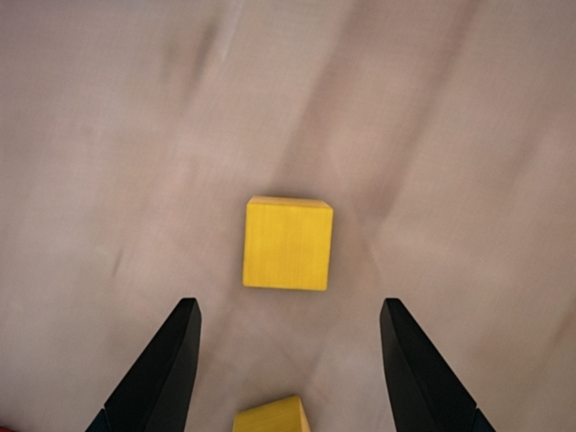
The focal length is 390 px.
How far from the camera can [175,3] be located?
0.15 meters

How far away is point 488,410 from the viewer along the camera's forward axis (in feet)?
0.58

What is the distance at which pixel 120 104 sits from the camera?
154mm

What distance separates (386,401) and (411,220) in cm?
8.3

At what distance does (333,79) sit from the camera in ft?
0.51

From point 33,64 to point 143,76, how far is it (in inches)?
1.68

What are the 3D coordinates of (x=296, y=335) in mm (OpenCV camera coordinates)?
(4, 53, 169)

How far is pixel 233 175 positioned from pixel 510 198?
0.12 metres

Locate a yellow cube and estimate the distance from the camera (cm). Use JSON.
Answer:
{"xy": [273, 234], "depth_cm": 13.4}

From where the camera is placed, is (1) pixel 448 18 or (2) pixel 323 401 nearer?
(1) pixel 448 18

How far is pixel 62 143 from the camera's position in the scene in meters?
0.16

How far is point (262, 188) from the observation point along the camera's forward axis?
0.16m

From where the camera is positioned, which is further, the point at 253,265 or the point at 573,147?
the point at 573,147

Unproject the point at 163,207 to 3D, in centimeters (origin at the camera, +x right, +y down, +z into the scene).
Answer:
(-5.2, -0.4, 16.0)

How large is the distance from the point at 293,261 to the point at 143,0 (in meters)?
0.12

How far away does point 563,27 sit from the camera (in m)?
0.15

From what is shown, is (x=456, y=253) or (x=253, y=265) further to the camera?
(x=456, y=253)

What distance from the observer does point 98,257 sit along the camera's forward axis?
0.16 m
